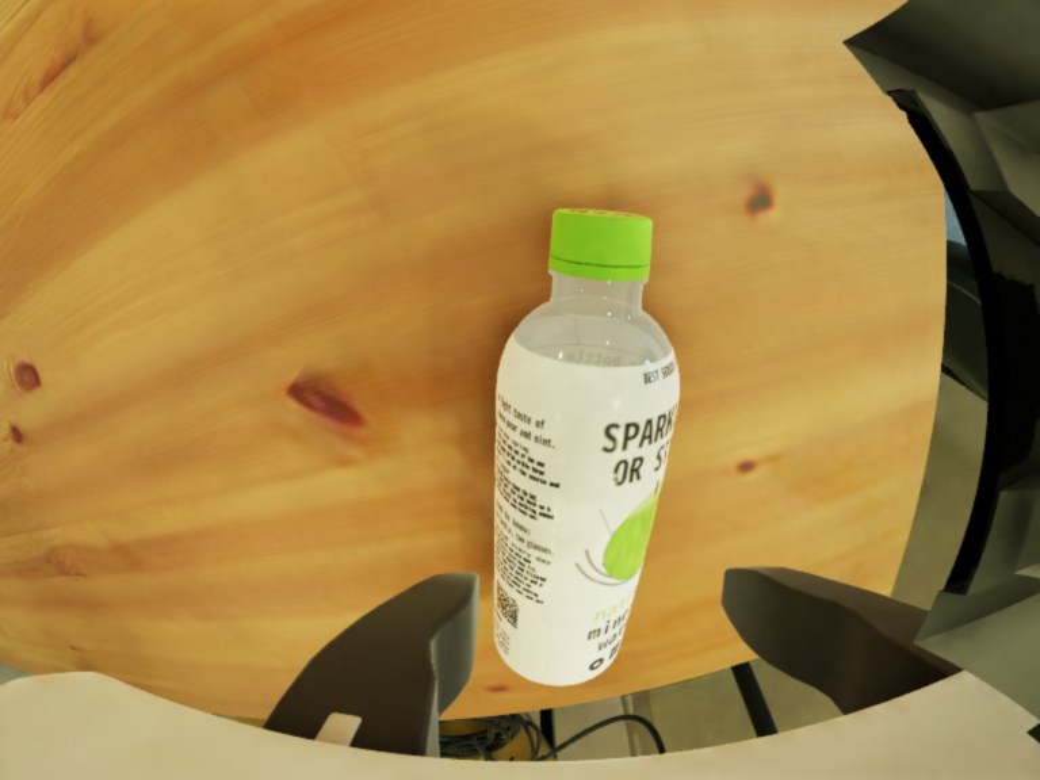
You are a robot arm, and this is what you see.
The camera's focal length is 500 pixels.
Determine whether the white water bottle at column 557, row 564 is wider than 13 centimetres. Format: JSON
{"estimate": false}

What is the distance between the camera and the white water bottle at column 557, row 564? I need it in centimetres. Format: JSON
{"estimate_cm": 15.9}

